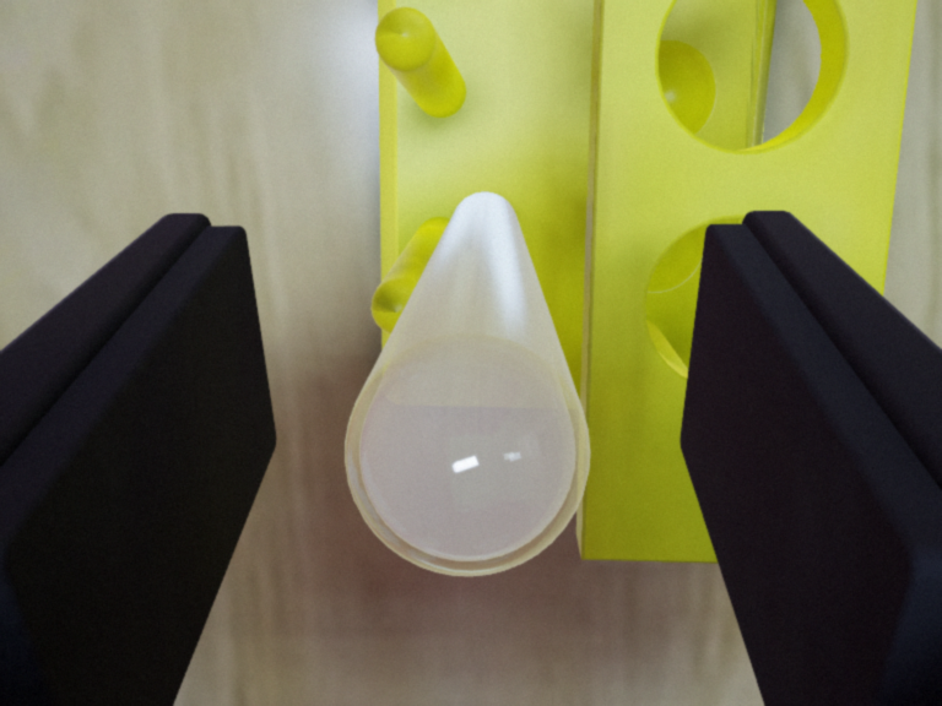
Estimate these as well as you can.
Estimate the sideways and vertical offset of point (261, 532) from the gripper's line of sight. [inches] Left: 2.2 inches, down: 4.3 inches
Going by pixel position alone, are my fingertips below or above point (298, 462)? Above
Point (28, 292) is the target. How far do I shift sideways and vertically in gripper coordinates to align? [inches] Left: 4.3 inches, down: 2.0 inches
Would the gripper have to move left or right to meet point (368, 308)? Left
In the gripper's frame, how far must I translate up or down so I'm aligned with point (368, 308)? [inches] Down: 2.1 inches
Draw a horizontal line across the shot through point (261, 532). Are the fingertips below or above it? Above
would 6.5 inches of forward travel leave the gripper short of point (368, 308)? Nope
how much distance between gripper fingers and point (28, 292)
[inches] 6.6 inches
